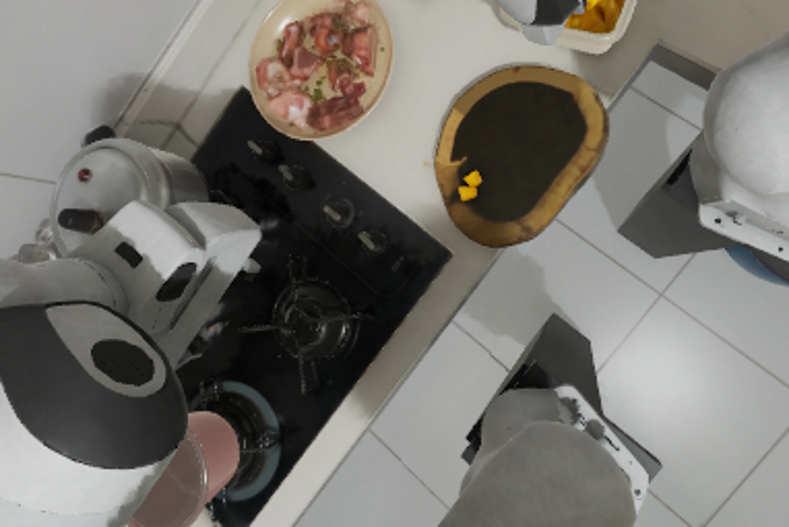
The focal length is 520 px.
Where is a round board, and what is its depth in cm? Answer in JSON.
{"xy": [538, 120], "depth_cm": 71.6}
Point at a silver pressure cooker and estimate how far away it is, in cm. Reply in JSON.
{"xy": [160, 166], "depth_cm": 71.6}
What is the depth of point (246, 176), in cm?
86.6
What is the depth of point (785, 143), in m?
0.320
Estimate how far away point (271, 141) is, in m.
0.859
